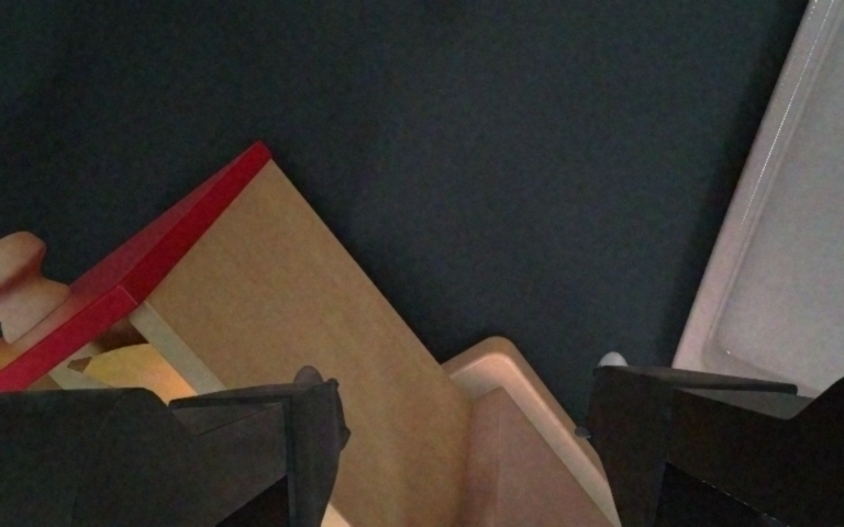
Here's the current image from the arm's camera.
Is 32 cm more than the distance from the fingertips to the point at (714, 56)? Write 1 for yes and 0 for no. 1
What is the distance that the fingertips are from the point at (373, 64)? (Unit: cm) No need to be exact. 13
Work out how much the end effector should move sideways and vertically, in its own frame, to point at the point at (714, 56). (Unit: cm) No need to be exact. right 7; up 6
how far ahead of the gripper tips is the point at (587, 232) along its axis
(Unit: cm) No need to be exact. 12
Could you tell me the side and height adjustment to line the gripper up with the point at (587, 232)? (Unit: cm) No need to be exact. right 4; up 1
